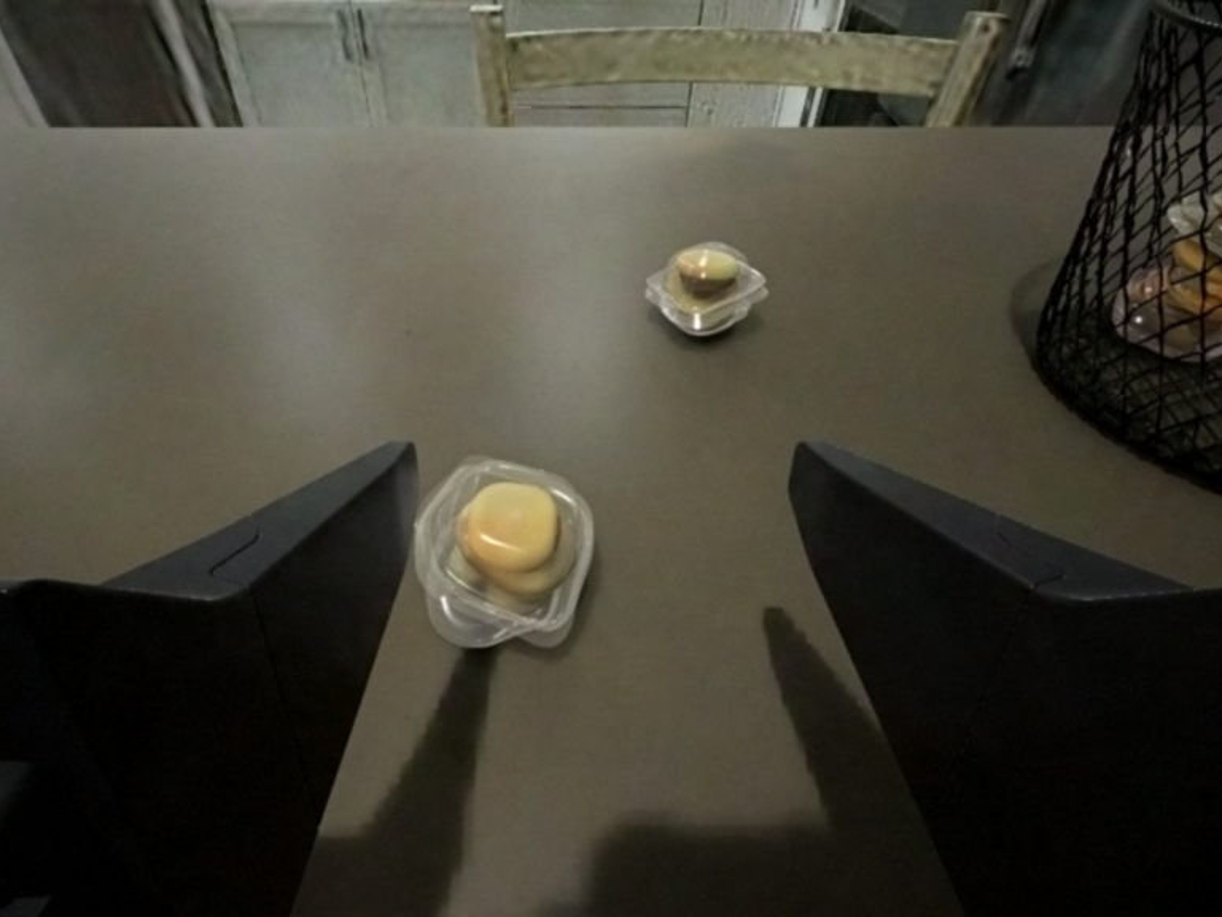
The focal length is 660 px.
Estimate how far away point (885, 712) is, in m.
0.087
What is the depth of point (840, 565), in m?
0.095
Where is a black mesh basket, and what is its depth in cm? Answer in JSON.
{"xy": [1106, 419], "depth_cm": 21.4}
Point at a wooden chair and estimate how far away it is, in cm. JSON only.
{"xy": [864, 66], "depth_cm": 59.7}
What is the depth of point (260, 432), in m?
0.214
